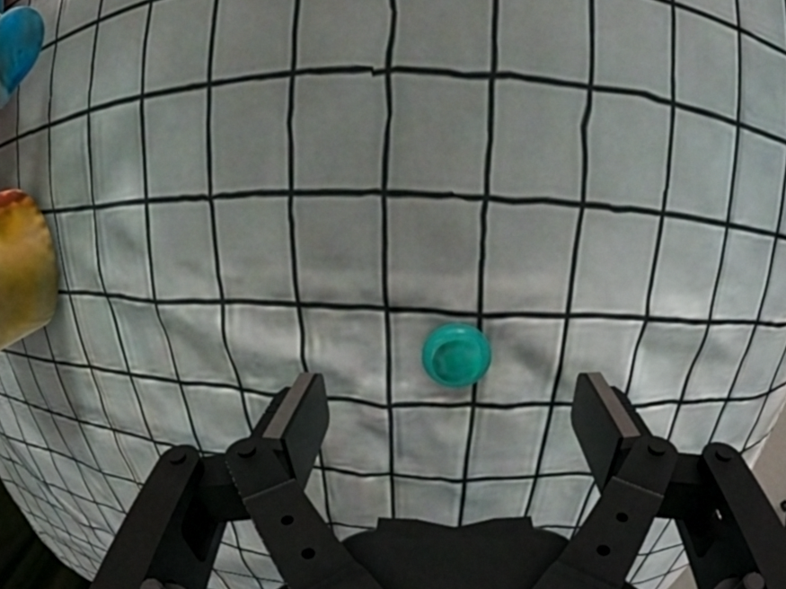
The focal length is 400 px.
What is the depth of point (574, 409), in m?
0.130
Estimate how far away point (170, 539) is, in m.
0.060
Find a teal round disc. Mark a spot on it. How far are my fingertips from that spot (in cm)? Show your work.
Where the fingertips would meet: pixel (450, 388), depth ≈ 13.7 cm
Teal round disc: pixel (465, 344), depth ≈ 16.0 cm
Ahead = object depth - fingertip depth = 16.0 - 13.7 = 2.3 cm
Right of the fingertips ≈ 0.6 cm
Down from the fingertips ≈ -1.3 cm
Total distance = √(ahead² + right² + down²) = √(2.3² + 0.6² + (-1.3)²) = 2.7 cm
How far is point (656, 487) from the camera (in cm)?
7.4
